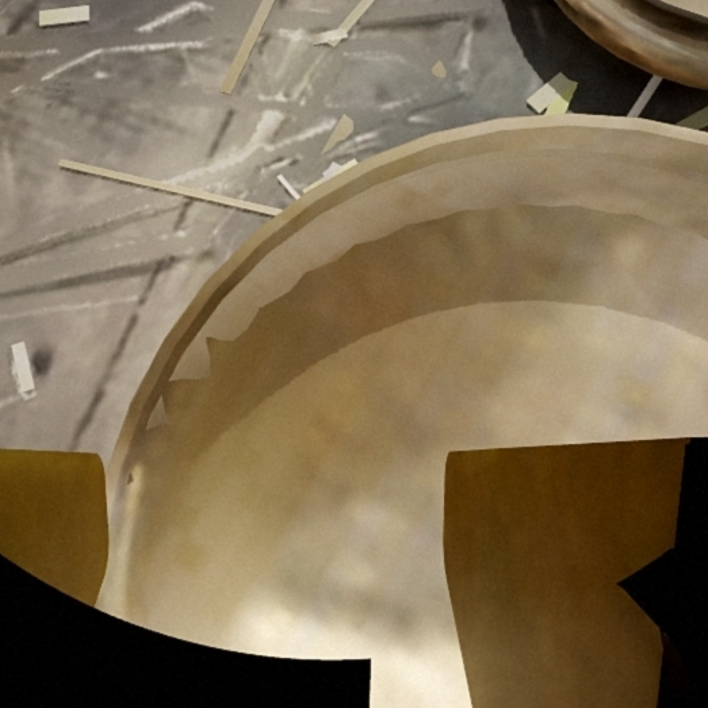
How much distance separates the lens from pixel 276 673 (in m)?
0.017

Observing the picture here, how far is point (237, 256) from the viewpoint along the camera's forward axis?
15.2cm

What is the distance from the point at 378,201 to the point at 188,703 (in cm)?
14.9

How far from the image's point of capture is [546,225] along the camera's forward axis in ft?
0.578

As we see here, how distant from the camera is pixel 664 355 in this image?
170 millimetres

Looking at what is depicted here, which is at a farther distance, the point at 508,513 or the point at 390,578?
the point at 390,578

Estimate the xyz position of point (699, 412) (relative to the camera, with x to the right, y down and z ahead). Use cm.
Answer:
(6.8, 1.1, 16.7)

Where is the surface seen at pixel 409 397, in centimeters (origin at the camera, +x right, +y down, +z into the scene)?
(1.1, 0.9, 17.2)

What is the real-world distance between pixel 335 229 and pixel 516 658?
0.109 metres

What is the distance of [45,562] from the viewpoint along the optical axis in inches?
3.17

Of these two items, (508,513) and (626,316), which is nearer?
(508,513)

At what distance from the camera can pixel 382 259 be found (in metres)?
0.177

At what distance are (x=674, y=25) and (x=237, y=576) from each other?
0.206m

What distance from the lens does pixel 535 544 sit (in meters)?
0.061

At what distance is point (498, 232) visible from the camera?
17.7cm

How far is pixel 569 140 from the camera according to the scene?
0.157 metres

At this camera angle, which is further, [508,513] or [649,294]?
[649,294]

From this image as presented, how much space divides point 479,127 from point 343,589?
0.301 ft

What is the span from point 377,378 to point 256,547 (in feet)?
0.138

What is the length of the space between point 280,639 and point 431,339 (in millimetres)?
67

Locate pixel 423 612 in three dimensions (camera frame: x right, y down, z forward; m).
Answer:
(0.013, 0.050, 0.161)
